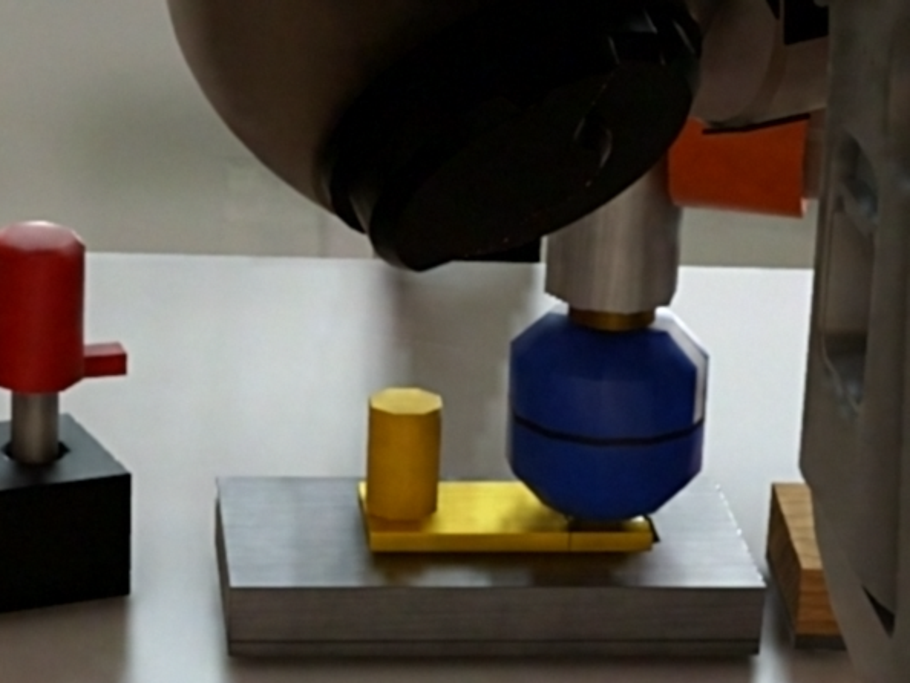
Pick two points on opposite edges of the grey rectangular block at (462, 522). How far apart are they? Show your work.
True span ~ 12.7 cm
Endpoints: (214, 523), (733, 521)
Span in the image = sqrt((733 - 214)**2 + (523 - 521)**2) = 519 px
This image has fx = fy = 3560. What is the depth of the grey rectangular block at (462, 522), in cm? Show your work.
Depth = focal length * true span / span in the image = 3560 * 12.7 / 519 = 87.1 cm
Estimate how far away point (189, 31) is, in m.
0.540
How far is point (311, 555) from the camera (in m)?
0.843
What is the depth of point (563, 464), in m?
0.836
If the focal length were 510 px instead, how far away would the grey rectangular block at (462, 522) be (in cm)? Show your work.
Depth = focal length * true span / span in the image = 510 * 12.7 / 519 = 12.5 cm
